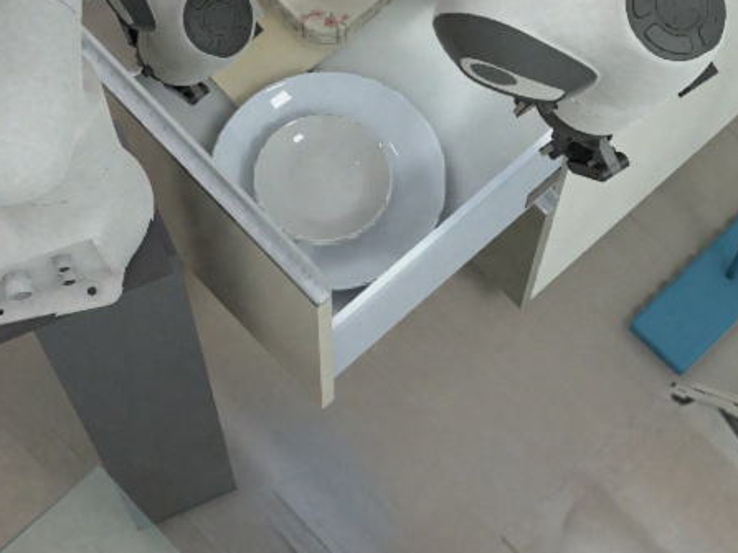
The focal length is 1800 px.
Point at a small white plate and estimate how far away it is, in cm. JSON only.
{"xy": [302, 174], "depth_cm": 198.4}
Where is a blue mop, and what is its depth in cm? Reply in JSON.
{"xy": [712, 289], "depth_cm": 245.6}
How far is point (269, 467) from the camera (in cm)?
240.2
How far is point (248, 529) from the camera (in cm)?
237.5
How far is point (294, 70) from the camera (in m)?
2.046
